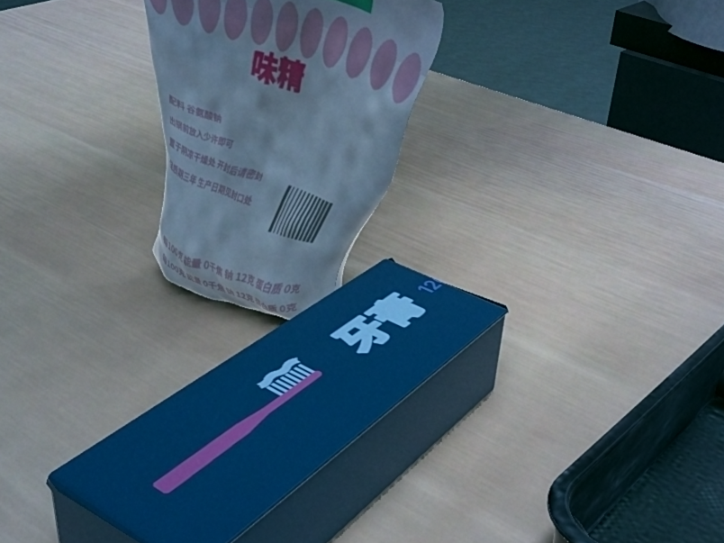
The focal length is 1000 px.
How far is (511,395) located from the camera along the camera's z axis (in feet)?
1.247

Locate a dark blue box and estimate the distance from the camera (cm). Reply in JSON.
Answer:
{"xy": [390, 337], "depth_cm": 34.2}

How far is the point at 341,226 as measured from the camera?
38.9 cm

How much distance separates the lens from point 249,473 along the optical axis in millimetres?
281

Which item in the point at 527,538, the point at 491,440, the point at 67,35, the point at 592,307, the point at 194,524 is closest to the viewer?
the point at 194,524

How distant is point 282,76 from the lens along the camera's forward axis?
0.375 meters

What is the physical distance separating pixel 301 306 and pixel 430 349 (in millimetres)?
85

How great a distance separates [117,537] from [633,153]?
1.365ft

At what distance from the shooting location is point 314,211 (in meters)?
0.387

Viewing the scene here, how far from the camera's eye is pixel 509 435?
0.360 meters

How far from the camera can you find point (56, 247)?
0.457 meters

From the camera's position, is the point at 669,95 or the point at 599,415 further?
the point at 669,95

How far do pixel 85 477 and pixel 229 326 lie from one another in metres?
0.140

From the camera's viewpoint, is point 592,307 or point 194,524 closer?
point 194,524

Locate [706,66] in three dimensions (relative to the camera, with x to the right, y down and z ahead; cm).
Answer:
(25.2, -15.0, 72.4)

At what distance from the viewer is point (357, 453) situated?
0.303m

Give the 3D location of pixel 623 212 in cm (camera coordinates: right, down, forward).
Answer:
(13.7, -3.1, 51.8)

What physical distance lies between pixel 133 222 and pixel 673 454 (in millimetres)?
270
